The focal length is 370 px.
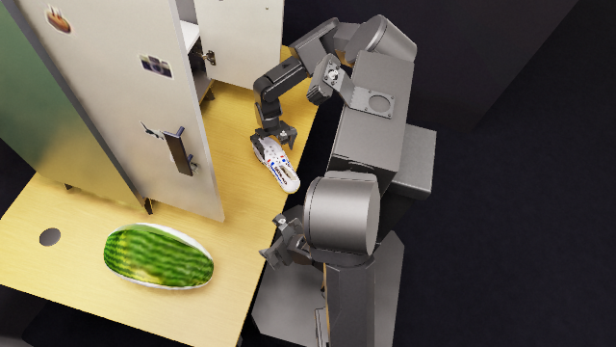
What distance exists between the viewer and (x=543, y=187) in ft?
7.619

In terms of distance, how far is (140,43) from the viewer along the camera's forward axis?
1.735 feet

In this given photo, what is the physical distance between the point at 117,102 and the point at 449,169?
6.720 ft

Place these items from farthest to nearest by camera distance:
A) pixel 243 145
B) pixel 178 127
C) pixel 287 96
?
pixel 287 96, pixel 243 145, pixel 178 127

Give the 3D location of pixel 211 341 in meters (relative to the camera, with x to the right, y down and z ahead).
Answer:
(-0.272, 0.473, 1.047)

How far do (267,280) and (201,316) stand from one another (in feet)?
1.888

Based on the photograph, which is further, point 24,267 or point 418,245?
point 418,245

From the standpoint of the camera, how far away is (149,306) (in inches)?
42.30

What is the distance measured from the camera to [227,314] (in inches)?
42.76

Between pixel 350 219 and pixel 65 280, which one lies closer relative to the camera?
pixel 350 219

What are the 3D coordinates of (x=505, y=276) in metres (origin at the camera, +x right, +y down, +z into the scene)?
(1.070, 0.554, 2.014)

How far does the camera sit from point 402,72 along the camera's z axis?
0.715 m

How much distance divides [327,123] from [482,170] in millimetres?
1017

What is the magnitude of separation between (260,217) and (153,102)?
0.663m

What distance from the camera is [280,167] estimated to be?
51.30 inches

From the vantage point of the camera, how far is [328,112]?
7.992ft

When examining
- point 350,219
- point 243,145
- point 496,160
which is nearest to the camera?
point 350,219

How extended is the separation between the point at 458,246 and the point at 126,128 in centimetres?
184.9

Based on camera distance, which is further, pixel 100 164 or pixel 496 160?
pixel 496 160

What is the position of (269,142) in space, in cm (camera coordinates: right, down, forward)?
(-13.6, -11.2, 133.5)

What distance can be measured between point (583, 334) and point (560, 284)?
0.253m

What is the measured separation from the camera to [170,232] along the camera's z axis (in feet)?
3.420

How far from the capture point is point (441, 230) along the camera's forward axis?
2105mm
